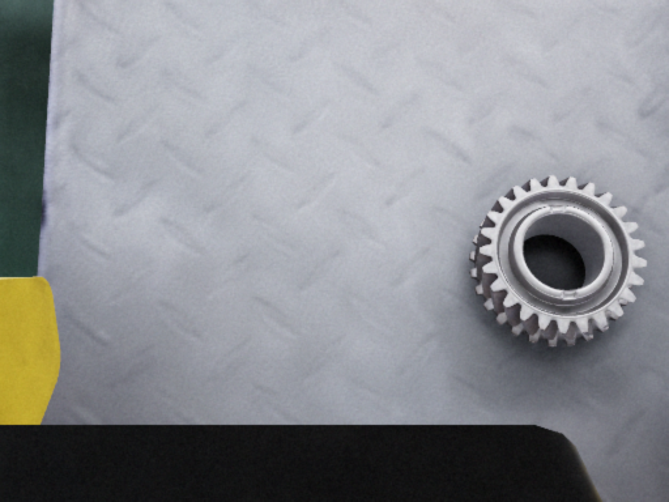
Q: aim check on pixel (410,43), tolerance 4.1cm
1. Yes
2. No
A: 1. Yes
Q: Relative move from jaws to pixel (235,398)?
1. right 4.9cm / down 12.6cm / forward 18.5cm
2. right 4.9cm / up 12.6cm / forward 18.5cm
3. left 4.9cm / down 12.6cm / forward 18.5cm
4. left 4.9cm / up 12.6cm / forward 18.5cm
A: 3. left 4.9cm / down 12.6cm / forward 18.5cm
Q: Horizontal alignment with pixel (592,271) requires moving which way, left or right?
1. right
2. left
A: 1. right
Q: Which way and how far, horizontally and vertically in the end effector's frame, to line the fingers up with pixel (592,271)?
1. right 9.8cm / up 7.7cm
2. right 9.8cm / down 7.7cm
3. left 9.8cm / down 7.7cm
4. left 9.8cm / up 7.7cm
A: 2. right 9.8cm / down 7.7cm
